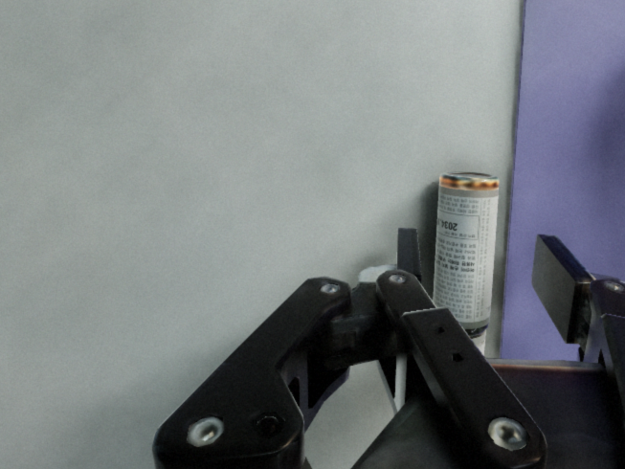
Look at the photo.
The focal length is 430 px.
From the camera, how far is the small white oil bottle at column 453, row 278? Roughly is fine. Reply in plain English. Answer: It's about 0.17 metres away.
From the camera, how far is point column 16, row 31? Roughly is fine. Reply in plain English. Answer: It's about 0.20 metres away.
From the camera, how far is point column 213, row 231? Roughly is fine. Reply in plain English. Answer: It's about 0.20 metres away.
